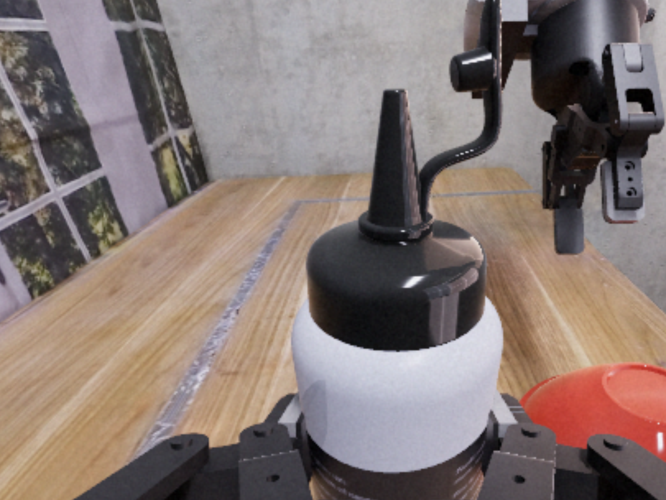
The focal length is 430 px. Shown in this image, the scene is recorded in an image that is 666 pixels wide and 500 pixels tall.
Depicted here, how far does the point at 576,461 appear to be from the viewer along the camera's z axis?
92mm

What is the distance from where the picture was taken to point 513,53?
313 millimetres

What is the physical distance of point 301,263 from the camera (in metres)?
0.618

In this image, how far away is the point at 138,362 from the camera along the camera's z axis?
1.444ft

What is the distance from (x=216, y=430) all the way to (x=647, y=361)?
1.222 feet

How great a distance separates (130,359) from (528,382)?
1.241 ft

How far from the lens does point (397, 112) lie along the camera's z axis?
0.097 m

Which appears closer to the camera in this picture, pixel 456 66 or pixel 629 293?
pixel 456 66

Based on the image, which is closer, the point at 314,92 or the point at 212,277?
the point at 212,277

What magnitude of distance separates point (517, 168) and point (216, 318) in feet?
2.753

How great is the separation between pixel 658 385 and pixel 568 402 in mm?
58

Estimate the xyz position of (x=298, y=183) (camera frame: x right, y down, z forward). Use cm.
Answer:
(-6.8, -14.8, 104.8)

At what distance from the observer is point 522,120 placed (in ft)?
3.257

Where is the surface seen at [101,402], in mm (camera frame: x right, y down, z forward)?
(-194, 134, 392)

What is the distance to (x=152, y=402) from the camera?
382 mm

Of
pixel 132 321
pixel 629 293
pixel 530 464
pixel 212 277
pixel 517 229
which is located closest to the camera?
pixel 530 464

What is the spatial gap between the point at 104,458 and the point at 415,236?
0.334 metres

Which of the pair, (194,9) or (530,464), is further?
(194,9)

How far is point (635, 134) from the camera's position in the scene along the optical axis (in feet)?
0.752

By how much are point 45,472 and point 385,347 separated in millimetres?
343

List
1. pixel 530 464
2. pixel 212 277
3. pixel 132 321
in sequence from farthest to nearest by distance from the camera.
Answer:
pixel 212 277
pixel 132 321
pixel 530 464

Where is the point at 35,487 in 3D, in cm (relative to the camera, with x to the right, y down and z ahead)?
(-20.1, 16.7, 31.4)

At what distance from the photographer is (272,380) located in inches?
15.23
